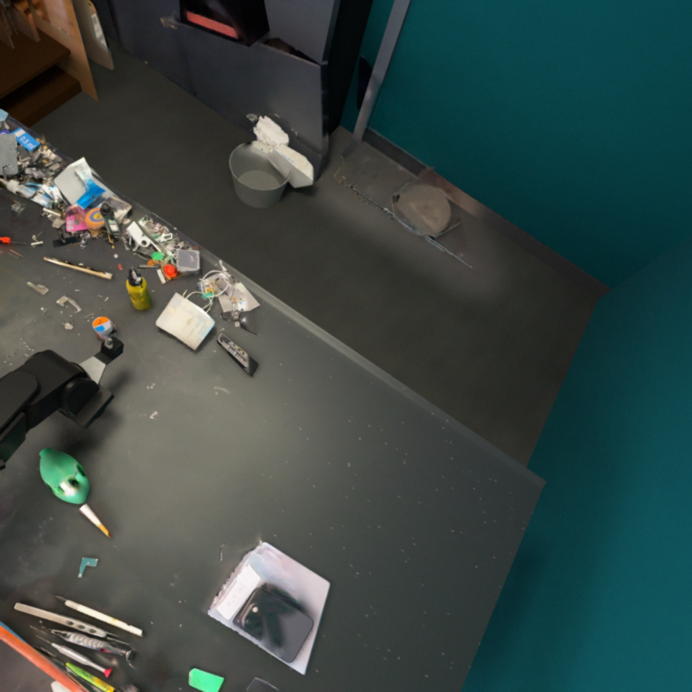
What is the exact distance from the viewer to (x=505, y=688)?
1.22 meters

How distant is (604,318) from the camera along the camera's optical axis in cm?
206.6

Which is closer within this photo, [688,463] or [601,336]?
[688,463]

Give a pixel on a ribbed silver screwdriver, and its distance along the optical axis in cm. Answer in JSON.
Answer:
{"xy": [74, 636], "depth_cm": 74.8}

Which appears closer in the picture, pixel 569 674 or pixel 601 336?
pixel 569 674

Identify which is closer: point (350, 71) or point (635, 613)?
point (635, 613)

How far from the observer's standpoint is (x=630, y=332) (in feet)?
5.83

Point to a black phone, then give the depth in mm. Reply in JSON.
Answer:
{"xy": [260, 621], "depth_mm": 805}

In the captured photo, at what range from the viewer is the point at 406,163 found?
226.2 cm

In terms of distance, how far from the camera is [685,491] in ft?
3.57

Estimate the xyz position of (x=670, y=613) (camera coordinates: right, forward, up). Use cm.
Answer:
(60.5, 93.8, -50.1)

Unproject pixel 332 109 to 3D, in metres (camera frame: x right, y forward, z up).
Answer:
(-0.055, 2.101, 0.988)

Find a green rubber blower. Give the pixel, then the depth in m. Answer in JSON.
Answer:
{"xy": [73, 486], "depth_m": 0.798}

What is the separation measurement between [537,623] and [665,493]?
0.45 m

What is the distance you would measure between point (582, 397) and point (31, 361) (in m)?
1.71

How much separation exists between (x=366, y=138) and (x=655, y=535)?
1.89 m

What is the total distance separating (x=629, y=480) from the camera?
128.3cm

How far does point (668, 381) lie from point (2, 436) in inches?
60.19

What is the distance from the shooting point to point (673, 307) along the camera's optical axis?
161.9cm

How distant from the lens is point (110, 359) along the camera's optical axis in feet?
2.69
